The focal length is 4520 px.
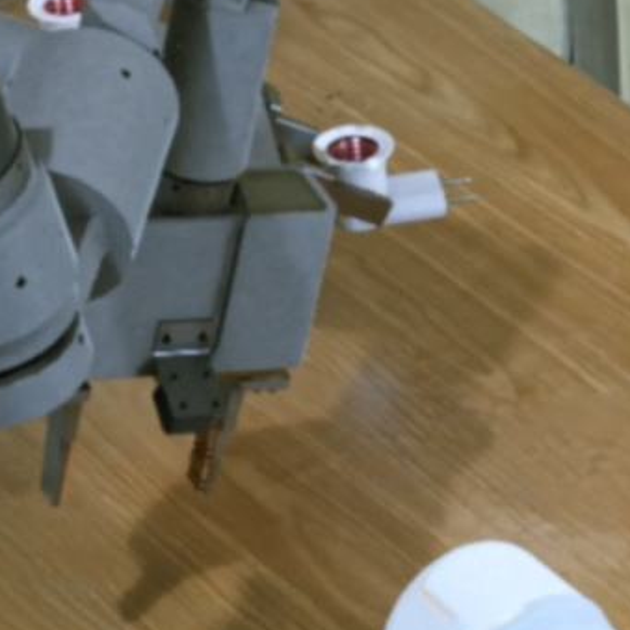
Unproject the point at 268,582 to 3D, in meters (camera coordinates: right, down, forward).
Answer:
(-0.023, 0.134, 2.261)

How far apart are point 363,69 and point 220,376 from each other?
0.623m

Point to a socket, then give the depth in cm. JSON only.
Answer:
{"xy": [350, 164], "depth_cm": 240.3}

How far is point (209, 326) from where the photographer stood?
2.059m

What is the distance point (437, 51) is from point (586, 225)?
0.722 feet

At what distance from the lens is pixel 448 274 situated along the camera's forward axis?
248.7 centimetres

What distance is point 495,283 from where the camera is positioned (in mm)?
2476

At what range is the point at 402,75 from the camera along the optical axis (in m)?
2.673

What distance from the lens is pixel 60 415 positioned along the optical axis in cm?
207.8

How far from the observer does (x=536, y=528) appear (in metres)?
2.282

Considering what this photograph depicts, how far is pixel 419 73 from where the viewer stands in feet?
8.772

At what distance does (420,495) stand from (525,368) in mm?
124

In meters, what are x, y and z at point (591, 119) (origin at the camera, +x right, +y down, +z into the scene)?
(0.160, -0.113, 2.615)

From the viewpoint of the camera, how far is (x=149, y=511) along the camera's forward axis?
7.609 feet
